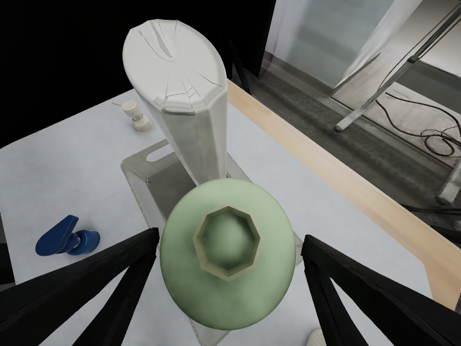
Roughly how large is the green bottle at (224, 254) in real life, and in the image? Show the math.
Real size ≈ 7.4 cm
Edges: (159, 254), (295, 254)
Size in the image = 295 − 159 = 136 px
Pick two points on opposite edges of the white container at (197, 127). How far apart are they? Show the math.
Real size ≈ 5.0 cm
Edges: (153, 119), (226, 72)
Size in the image = √((226 − 153)² + (119 − 72)²) = 87 px
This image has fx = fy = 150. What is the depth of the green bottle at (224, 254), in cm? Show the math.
Distance = focal length × real size ÷ size in the image = 150 × 7.4 ÷ 136 = 8.2 cm
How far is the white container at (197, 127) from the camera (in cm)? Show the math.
Distance = focal length × real size ÷ size in the image = 150 × 5.0 ÷ 87 = 8.6 cm
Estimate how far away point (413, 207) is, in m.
0.86
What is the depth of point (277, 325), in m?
0.20
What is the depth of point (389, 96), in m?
1.30
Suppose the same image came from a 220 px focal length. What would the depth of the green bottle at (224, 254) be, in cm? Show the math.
Distance = focal length × real size ÷ size in the image = 220 × 7.4 ÷ 136 = 12.0 cm
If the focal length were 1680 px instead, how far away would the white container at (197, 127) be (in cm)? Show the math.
Distance = focal length × real size ÷ size in the image = 1680 × 5.0 ÷ 87 = 96.6 cm
